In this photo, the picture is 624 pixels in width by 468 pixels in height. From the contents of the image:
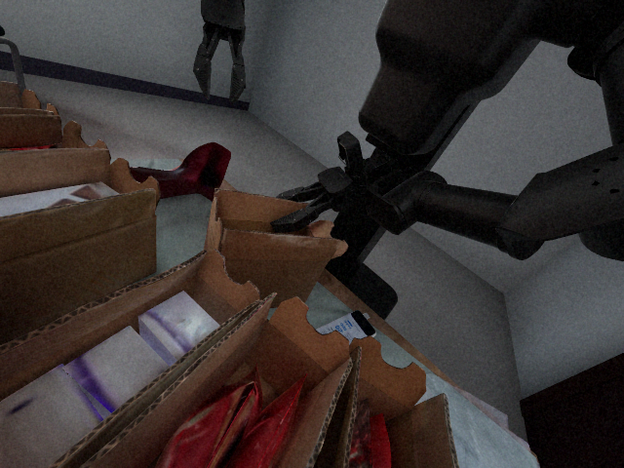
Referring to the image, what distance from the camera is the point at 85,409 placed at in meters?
0.205

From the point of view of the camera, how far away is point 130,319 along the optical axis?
0.269m

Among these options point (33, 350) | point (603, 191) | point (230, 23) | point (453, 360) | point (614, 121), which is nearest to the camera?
point (33, 350)

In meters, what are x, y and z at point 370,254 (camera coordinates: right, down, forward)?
(0.474, 0.169, 1.917)

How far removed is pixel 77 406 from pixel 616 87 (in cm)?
65.5

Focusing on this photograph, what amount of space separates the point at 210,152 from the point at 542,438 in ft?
5.975

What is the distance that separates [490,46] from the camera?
373 millimetres

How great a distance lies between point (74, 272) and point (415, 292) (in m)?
1.832

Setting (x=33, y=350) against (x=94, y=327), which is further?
(x=94, y=327)

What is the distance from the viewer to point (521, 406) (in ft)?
4.245

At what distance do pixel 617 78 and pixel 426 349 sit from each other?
1.382 meters

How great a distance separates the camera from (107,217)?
0.316 metres

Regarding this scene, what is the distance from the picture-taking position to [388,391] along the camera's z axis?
30.6 cm

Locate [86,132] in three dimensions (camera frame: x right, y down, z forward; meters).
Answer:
(-1.568, -0.708, 1.656)

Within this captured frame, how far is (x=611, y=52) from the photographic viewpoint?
0.301 m

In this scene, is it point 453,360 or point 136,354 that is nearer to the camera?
point 136,354

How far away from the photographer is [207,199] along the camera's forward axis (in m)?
0.710
